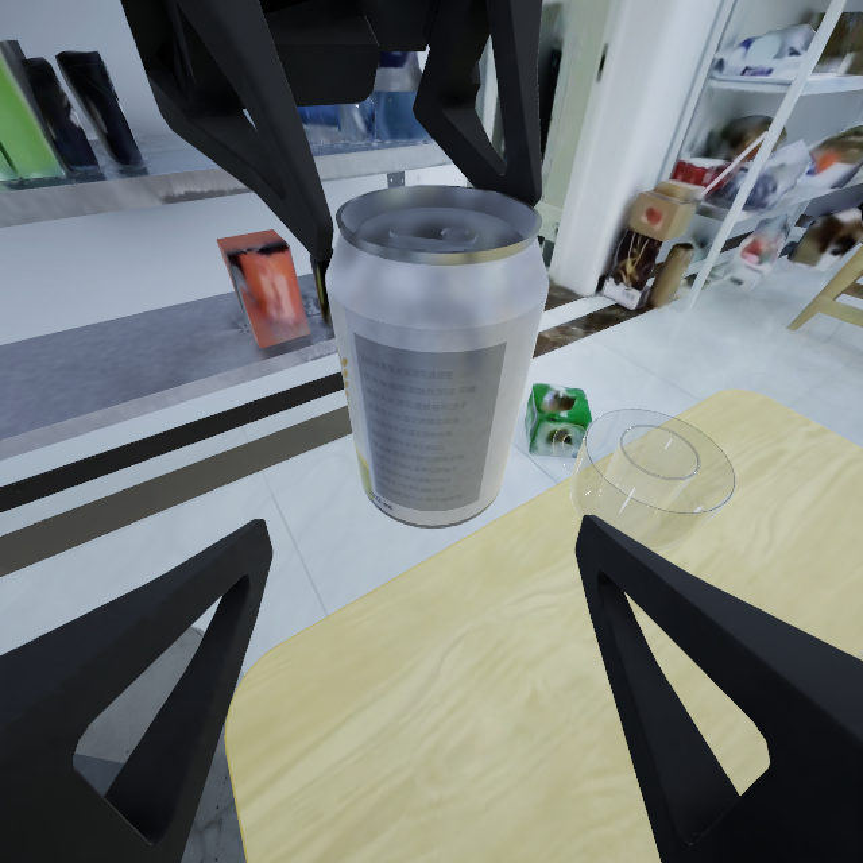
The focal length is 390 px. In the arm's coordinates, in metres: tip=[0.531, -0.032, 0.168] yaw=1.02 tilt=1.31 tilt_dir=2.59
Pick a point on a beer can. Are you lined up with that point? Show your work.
Beer can: at (426, 302)
Spot straight below the gripper: (425, 692)
Error right in the picture ≈ 0.001 m
Error up in the picture ≈ 0.029 m
Picture right, in the arm's axes = (cos(yaw), sin(yaw)) = (cos(1.02), sin(1.02)) = (0.523, 0.852)
Picture up, in the arm's axes = (-sin(yaw), cos(yaw)) = (-0.852, 0.523)
Move = error right × picture right + error up × picture up = 0.001 × (0.523, 0.852) + 0.029 × (-0.852, 0.523) = (-0.024, 0.016) m
Goal = tip + move = (0.531, -0.032) + (-0.024, 0.016) = (0.507, -0.016) m
Distance to move = √((-0.024)² + 0.016²) = 0.029 m
Lined up (within 0.02 m)? 0.029 ≥ 0.02, so no
